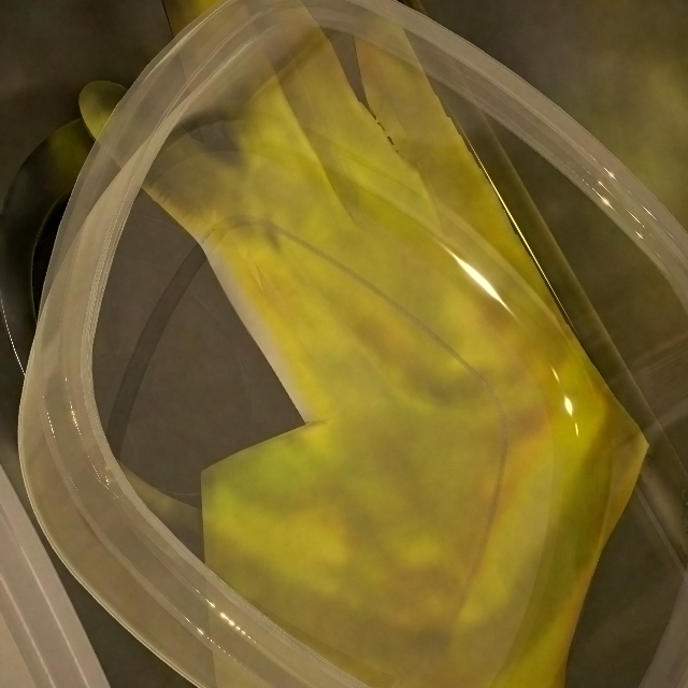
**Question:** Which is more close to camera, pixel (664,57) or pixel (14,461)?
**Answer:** I'd say pixel (14,461).

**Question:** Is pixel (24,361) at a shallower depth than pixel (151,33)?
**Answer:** yep

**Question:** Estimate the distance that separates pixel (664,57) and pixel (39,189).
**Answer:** Estimated: 16.4 centimetres.

